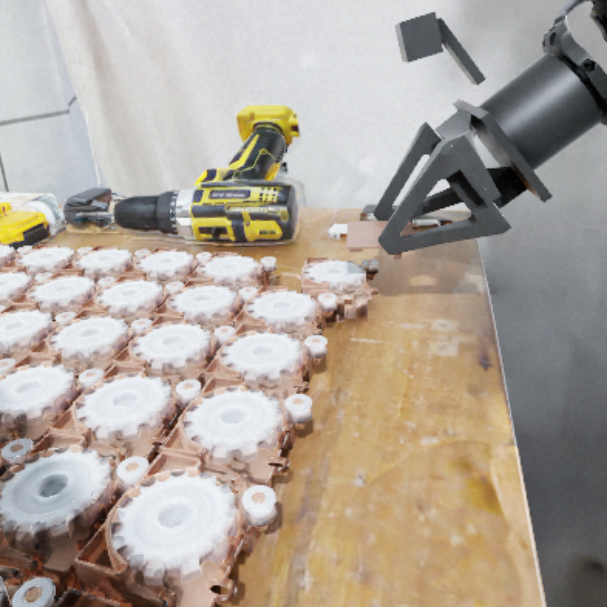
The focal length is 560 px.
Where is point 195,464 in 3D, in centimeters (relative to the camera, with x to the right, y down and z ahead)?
(-4.6, 6.7, 24.3)

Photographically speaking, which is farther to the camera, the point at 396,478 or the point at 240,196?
the point at 240,196

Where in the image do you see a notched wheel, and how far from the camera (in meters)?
(149, 542), 0.208 meters

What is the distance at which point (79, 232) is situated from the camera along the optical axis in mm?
637

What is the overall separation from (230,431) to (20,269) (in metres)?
0.297

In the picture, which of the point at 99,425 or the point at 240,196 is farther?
the point at 240,196

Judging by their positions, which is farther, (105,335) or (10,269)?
(10,269)

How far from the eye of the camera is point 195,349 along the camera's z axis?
0.327 metres

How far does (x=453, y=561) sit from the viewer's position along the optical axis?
0.230m

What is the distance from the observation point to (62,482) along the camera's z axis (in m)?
0.241

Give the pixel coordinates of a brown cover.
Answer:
[362,229]

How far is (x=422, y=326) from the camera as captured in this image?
401 mm

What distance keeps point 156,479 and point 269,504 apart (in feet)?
0.166

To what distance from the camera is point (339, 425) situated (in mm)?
307

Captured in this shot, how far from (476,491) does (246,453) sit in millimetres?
105

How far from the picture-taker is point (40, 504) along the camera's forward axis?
0.744ft

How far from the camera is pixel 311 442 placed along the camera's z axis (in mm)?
296

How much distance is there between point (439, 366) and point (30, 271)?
340mm

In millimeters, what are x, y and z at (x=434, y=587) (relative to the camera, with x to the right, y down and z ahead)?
(49, 105, 221)
